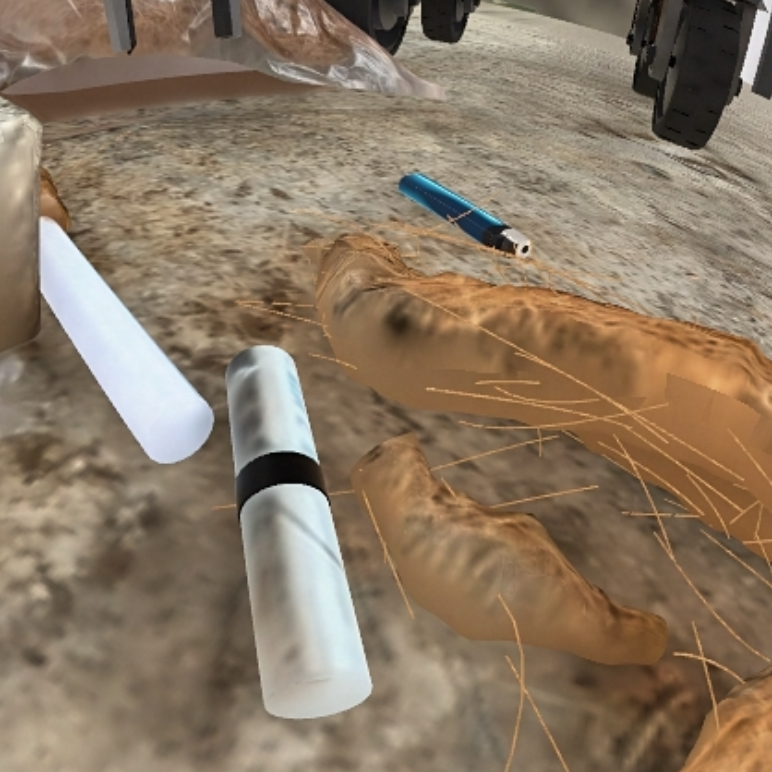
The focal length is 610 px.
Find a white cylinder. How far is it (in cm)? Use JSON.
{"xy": [320, 658], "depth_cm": 9.3}
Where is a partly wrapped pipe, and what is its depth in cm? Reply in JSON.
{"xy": [180, 427], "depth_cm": 14.2}
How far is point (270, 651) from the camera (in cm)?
9.8
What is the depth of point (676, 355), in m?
0.112
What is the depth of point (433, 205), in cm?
27.5
